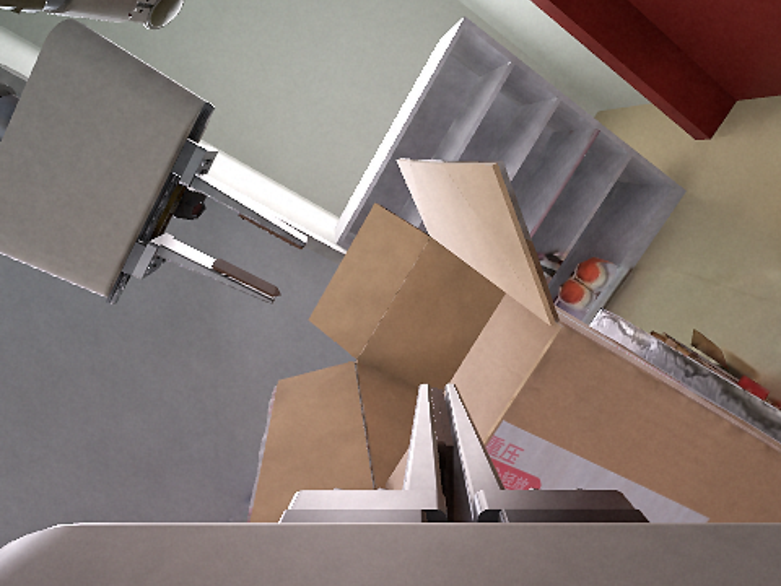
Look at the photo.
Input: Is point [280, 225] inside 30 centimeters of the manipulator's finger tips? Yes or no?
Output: yes
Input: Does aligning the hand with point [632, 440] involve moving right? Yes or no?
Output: yes
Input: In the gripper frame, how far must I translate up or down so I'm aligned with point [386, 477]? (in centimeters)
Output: Move the gripper 7.9 centimeters down.
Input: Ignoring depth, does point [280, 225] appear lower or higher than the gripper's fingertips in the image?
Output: Point [280, 225] is higher in the image.
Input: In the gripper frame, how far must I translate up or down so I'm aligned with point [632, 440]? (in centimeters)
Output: You'd move 2.7 centimeters down.
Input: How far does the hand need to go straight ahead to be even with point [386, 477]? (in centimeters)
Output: Point [386, 477] is 11.2 centimeters ahead.
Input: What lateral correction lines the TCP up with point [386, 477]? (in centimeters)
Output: That's 2.6 centimeters left.
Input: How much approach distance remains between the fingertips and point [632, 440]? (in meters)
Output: Around 0.045 meters forward.
